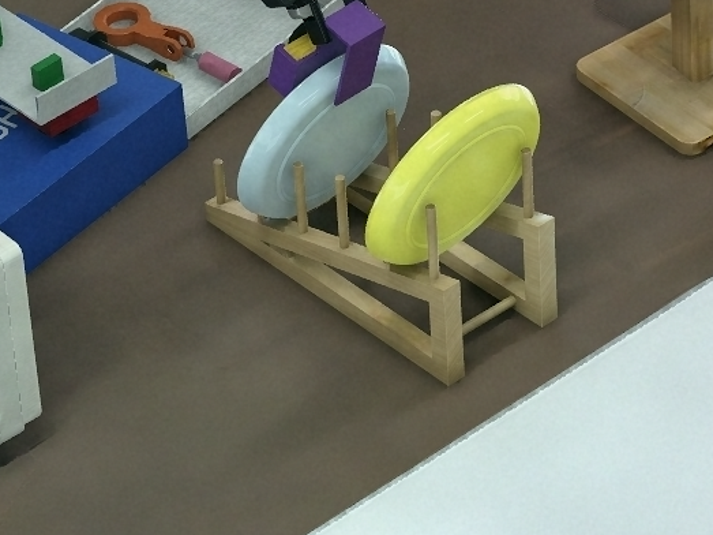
Query: i need the depth for the yellow plate seen at [471, 156]
Answer in metres. Roughly is fine.
Result: 3.4 m
Query: What's the distance to the wooden mug tree seen at [689, 51] from the camera position? Answer in metres. Roughly is fine.
Result: 3.8 m
Query: I'm wondering how far the purple blocky assembly seen at [351, 36] is from the wooden plate rack seen at [536, 292]. Answer in metres. Roughly is fine.
Result: 0.3 m
Query: Estimate how far from the lens the wooden plate rack seen at [536, 292] is. Answer in metres. Roughly is fine.
Result: 3.5 m
Query: What's the camera depth reading for the purple blocky assembly seen at [351, 36]? Answer in metres. Roughly is fine.
Result: 3.5 m
Query: How far does the camera sit from the point at [406, 210]? Answer in metres. Roughly is fine.
Result: 3.4 m
Query: More than 2 m between the camera and the point at [619, 251]? Reply YES or NO.
Result: YES
Query: What's the depth to the point at [363, 175]? Answer in metres. Roughly is fine.
Result: 3.7 m
